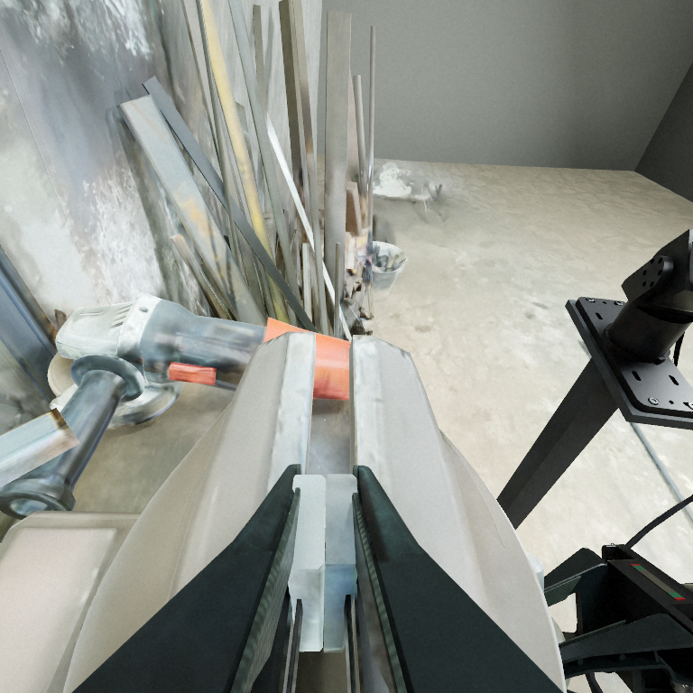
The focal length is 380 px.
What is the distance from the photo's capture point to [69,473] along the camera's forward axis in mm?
236

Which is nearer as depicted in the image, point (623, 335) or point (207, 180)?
point (623, 335)

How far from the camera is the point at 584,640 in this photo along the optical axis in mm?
192

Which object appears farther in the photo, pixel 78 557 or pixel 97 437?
pixel 97 437

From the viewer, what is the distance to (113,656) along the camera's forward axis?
0.041 metres

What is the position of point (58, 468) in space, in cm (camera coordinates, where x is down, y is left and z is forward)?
(7.5, 17.6, 23.2)

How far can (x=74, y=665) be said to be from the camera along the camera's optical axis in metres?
0.120

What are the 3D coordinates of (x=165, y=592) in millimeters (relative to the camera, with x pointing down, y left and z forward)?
(79, 58, 122)

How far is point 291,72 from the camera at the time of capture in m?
1.043

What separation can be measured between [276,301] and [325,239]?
520mm

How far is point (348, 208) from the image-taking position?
1.555 meters

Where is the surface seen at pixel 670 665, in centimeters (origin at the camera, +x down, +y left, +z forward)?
(15.1, -15.4, 18.0)

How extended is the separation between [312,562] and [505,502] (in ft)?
2.517

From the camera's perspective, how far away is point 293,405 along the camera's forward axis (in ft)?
0.498

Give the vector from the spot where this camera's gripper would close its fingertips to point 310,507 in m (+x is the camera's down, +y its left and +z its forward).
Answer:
(-0.002, 0.002, -0.018)

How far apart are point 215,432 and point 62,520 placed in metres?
0.092

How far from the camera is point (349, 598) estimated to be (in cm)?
8.0

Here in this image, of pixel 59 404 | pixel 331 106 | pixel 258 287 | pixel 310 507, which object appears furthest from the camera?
pixel 331 106

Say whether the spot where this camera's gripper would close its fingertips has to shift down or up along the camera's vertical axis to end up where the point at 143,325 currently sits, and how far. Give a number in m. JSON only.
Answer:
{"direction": "up", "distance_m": 0.054}

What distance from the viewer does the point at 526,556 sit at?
144 mm

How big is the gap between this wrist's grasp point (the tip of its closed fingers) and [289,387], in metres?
0.067

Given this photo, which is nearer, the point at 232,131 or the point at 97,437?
the point at 97,437

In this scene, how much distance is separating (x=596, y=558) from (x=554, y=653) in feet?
0.512

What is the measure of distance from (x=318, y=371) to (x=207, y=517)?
0.214m

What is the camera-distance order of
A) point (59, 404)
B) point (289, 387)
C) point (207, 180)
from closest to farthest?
point (289, 387), point (59, 404), point (207, 180)

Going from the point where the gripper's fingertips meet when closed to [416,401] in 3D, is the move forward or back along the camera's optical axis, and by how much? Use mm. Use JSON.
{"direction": "forward", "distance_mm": 71}

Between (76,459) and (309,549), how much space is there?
0.787 ft
